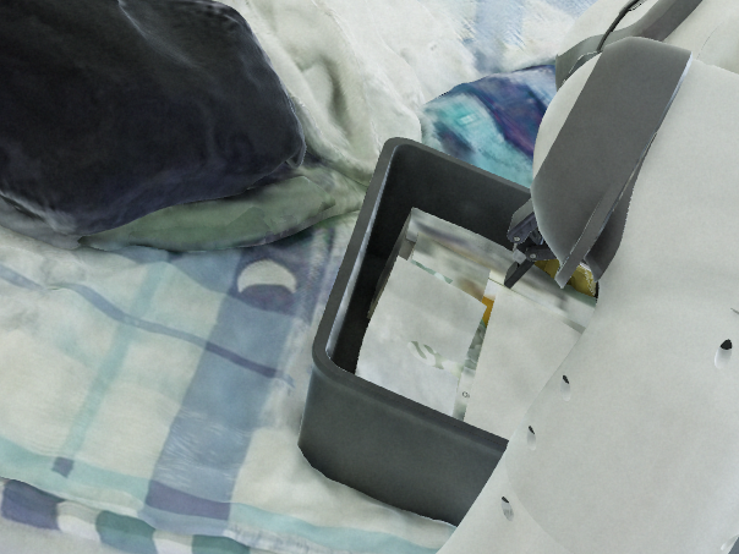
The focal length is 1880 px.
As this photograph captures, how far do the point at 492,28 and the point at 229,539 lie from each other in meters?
0.879

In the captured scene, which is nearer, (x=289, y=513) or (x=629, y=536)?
(x=629, y=536)

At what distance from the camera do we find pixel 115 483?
1302 mm

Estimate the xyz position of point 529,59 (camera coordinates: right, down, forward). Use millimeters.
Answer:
(168, -229, 1970)

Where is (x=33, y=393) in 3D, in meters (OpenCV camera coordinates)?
(-0.241, 0.083, 1.346)

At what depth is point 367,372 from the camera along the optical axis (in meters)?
1.396

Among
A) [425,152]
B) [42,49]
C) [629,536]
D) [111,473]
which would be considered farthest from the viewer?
[425,152]

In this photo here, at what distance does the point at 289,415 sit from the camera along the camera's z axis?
1.451 meters

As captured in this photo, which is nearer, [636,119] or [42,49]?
[636,119]

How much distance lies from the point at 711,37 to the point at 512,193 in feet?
2.200

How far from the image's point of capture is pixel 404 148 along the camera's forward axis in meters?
1.636

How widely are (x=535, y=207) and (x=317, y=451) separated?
56.7cm

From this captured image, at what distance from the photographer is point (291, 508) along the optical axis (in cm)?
134.9

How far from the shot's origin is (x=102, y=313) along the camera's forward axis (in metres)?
1.451

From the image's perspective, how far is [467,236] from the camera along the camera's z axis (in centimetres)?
159.1

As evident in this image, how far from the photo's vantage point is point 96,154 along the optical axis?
56.25 inches

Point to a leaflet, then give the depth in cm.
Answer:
(454, 264), 153.1 cm

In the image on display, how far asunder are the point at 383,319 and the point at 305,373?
3.80 inches
